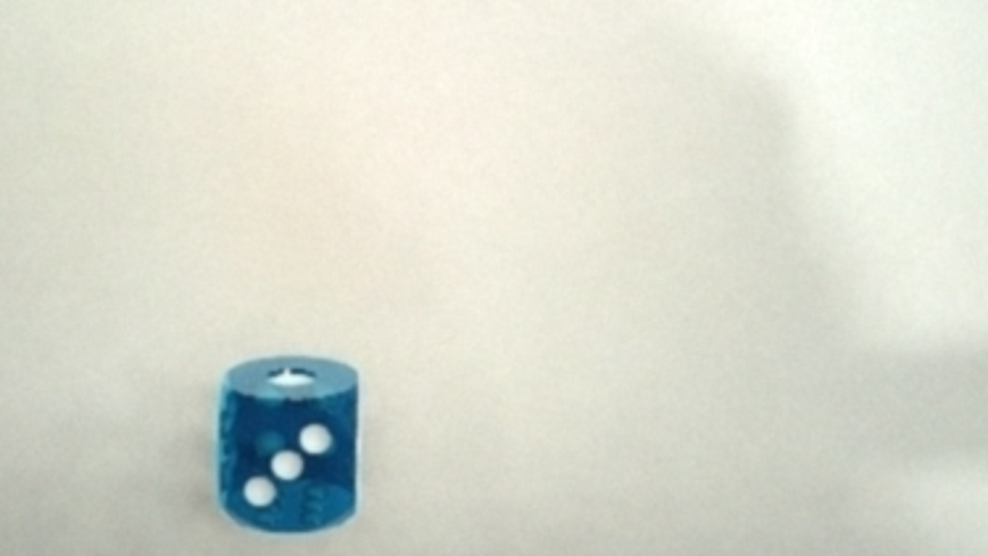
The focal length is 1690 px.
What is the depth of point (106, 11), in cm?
14.9
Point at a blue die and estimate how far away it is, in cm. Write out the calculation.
Location: (280, 415)
Edge pixels: (289, 355), (289, 532)
Size in the image = 532 - 355 = 177 px
Real size ~ 1.6 cm
Distance = focal length * real size / size in the image = 1690 * 1.6 / 177 = 15.3 cm
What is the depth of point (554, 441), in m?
0.155
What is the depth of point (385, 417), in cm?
15.5
